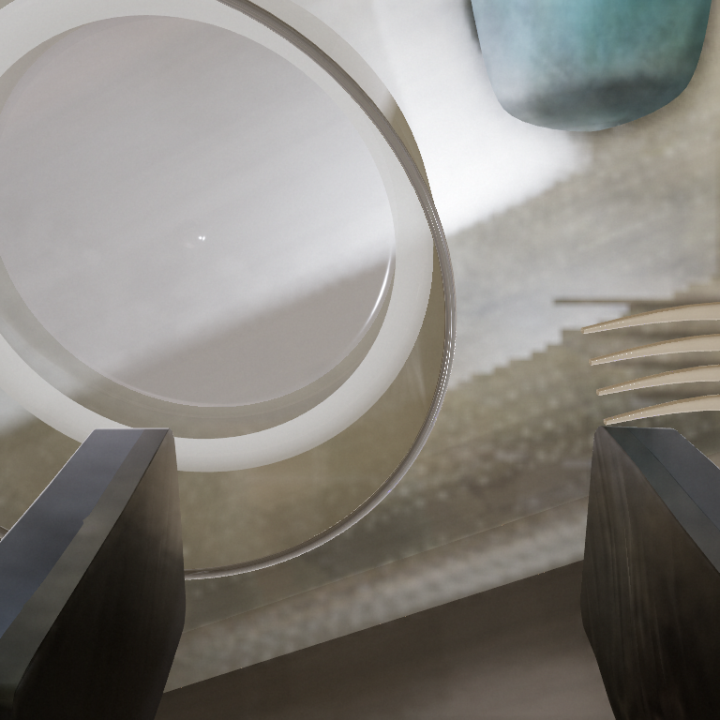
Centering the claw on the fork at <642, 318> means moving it 5.5 cm to the right and 0.0 cm up.
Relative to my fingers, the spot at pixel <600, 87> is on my right.
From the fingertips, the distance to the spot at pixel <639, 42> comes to 10.2 cm.
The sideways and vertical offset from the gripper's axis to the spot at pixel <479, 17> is 1.8 cm to the right and 5.5 cm up.
